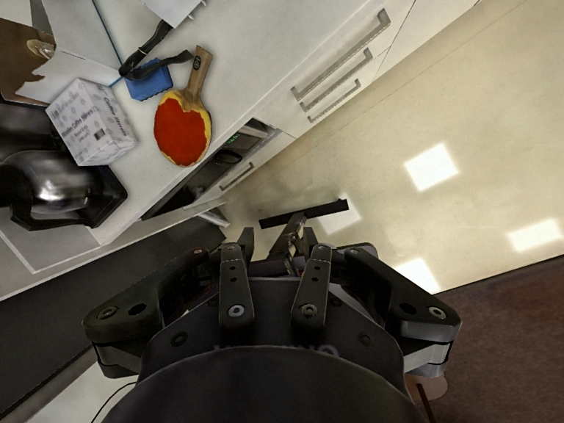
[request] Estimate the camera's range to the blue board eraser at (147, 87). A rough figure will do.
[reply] 42cm
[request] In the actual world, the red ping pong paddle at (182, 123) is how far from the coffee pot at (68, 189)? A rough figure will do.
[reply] 35cm
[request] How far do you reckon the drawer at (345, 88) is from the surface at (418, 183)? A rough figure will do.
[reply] 73cm
